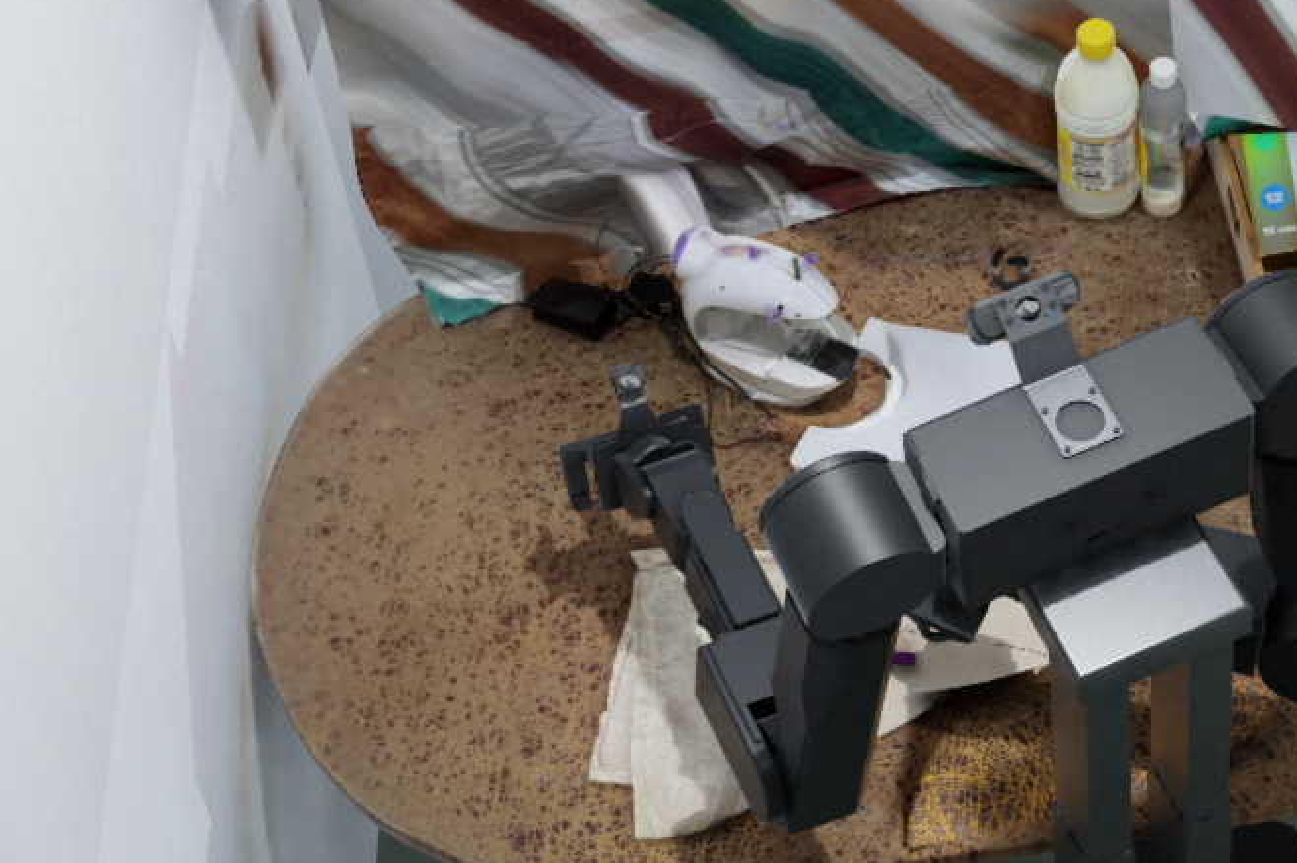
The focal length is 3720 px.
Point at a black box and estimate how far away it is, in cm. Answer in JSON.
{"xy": [558, 300], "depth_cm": 387.2}
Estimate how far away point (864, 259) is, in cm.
389.6
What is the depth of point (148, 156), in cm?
338.9
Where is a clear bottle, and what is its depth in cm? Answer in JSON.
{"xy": [1156, 142], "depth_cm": 379.1}
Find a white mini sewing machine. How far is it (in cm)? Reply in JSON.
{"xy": [751, 330], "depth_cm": 378.7}
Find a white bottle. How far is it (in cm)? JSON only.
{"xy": [1108, 95], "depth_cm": 374.3}
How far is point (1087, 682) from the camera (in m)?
2.964
